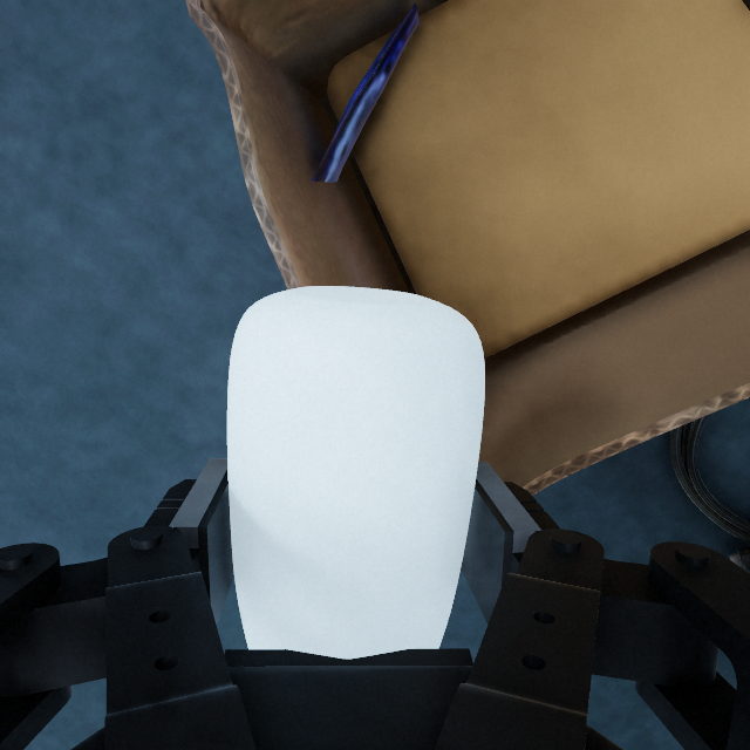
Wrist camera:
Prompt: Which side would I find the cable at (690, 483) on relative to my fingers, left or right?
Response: right

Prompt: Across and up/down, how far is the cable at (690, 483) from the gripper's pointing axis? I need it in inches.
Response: right: 6.4 / down: 2.5

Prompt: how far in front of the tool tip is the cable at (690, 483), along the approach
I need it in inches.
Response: 6.3

